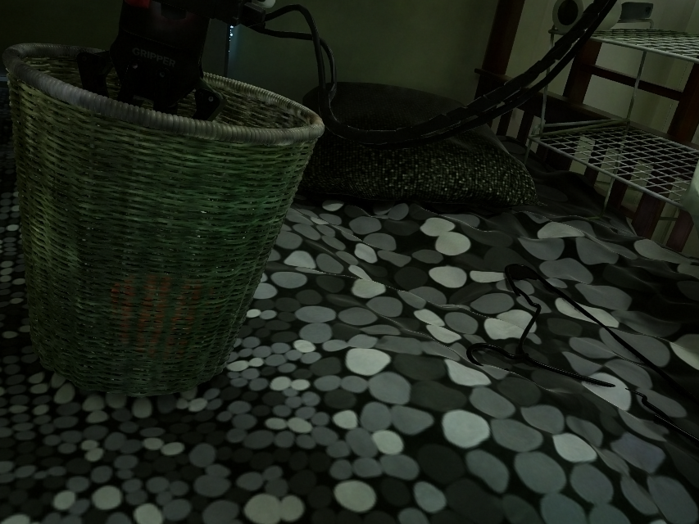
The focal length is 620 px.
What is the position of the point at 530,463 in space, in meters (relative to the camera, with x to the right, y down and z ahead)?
(0.162, 0.180, 0.558)

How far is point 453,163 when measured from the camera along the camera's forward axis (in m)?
1.095

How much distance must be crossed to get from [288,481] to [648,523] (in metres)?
0.319

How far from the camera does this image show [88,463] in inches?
19.21

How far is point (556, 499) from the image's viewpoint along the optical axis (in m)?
0.533

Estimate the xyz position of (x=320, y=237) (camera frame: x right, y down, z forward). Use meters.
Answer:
(-0.044, -0.037, 0.945)

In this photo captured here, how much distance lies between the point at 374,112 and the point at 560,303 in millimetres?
534

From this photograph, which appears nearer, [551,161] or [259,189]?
[259,189]

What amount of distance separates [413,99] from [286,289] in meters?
0.719

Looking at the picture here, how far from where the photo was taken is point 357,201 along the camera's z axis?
3.739ft

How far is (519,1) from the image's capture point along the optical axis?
1.844 m

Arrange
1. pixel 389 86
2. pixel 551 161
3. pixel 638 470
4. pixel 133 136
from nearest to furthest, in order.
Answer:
pixel 133 136 < pixel 638 470 < pixel 389 86 < pixel 551 161

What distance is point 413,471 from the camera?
1.753ft

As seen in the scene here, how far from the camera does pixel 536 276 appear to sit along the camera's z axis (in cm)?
92.8

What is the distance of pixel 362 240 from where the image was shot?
1018 millimetres

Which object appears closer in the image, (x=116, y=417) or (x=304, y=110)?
(x=116, y=417)

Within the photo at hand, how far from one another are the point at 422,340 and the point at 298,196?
507 mm
